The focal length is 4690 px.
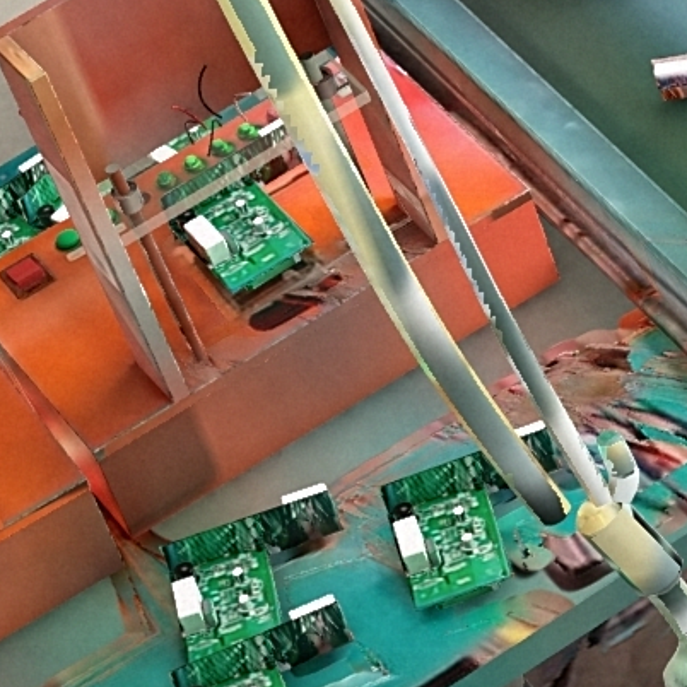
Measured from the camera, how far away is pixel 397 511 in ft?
8.714

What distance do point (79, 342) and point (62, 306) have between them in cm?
3.7

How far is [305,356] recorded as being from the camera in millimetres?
2727

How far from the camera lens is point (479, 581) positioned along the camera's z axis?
2609mm

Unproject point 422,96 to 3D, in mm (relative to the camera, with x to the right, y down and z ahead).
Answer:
(48, -149, 2834)

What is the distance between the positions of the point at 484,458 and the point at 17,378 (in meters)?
0.309

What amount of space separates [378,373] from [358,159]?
137 mm

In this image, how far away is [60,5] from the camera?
2.581 metres

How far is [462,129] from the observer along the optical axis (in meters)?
2.801

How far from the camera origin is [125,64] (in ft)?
8.602

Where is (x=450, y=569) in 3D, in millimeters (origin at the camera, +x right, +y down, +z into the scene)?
(60, 127, 2623)

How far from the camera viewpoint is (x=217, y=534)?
267.5cm

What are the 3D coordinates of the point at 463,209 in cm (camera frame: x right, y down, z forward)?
(7.1, -7.9, 274.7)

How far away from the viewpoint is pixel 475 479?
8.751 ft

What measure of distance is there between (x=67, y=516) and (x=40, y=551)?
26mm

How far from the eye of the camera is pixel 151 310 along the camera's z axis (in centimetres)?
265.4

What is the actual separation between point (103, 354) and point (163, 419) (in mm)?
71
